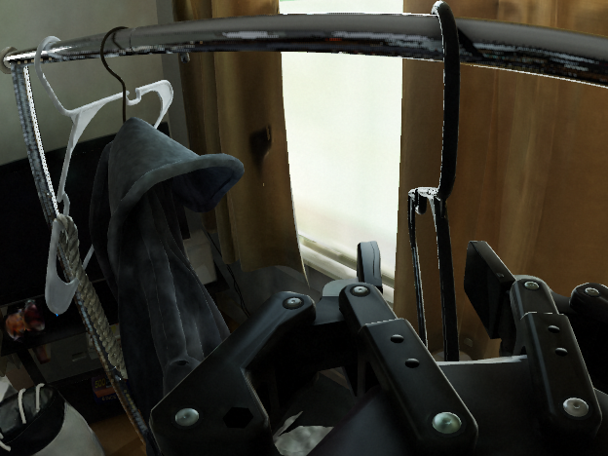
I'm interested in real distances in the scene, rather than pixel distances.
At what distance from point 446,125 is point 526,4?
2.401 ft

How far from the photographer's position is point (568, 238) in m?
0.736

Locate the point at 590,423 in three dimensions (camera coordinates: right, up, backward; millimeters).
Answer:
(50, -35, -61)

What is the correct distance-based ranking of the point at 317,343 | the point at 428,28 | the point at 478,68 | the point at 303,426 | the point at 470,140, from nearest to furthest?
the point at 317,343 < the point at 428,28 < the point at 478,68 < the point at 470,140 < the point at 303,426

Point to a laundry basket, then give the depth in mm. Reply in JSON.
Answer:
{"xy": [53, 447], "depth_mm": 1391}

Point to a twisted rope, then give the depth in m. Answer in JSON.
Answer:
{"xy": [87, 288], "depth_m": 0.482}

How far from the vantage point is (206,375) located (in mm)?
89

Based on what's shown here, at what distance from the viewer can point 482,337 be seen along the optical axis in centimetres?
106.8

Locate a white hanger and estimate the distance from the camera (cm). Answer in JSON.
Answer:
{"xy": [82, 119], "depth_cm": 47.4}

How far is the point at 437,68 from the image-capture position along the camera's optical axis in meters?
0.812

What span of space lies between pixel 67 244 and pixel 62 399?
4.788 feet

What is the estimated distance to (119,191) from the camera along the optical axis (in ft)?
0.983

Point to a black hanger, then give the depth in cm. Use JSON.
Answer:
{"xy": [443, 241], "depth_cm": 20.1}

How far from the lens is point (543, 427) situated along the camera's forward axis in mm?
67

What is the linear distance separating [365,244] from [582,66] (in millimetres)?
115

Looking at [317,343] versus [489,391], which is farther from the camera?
[317,343]

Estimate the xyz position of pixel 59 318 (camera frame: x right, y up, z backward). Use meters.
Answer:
(-1.064, -0.390, -1.684)

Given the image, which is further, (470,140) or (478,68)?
(470,140)

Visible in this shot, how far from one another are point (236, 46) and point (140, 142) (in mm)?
112

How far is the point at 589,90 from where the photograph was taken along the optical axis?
23.65 inches

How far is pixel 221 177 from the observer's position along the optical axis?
0.411m
